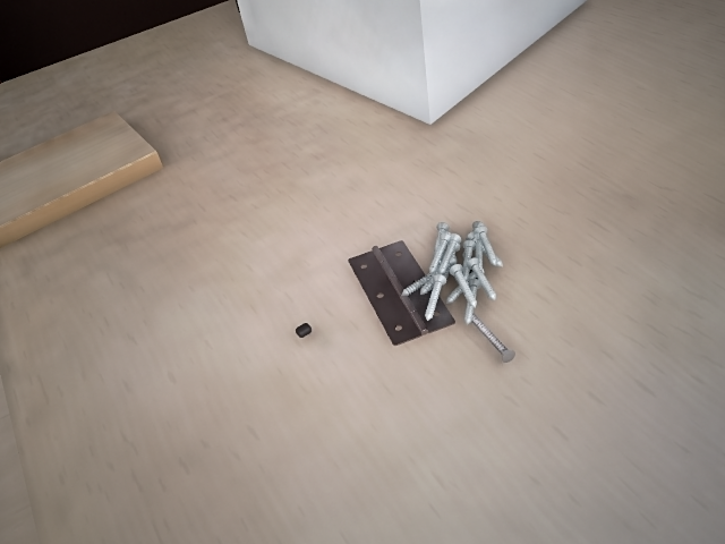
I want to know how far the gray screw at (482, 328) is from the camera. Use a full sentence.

In this image, the depth of the gray screw at (482, 328) is roughly 13.5 inches.

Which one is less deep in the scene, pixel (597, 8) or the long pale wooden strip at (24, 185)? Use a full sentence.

Comparing how far pixel (597, 8) and the long pale wooden strip at (24, 185) are from the camera, the nearer is the long pale wooden strip at (24, 185).

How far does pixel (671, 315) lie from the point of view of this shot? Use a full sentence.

Along the camera's viewing axis, pixel (671, 315) is 13.3 inches out.

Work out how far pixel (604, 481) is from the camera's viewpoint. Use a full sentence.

The estimated depth of pixel (604, 481) from the camera is 11.1 inches.

